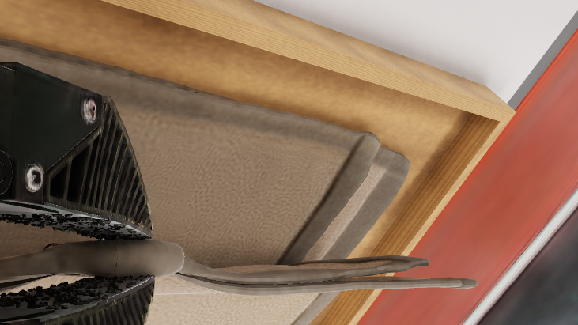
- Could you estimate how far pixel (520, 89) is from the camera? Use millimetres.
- 2020 millimetres
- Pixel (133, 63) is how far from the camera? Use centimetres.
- 26 centimetres
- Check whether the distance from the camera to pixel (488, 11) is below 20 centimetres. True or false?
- False
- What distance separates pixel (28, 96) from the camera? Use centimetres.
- 14 centimetres
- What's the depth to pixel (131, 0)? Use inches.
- 9 inches
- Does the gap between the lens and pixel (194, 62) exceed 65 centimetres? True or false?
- False
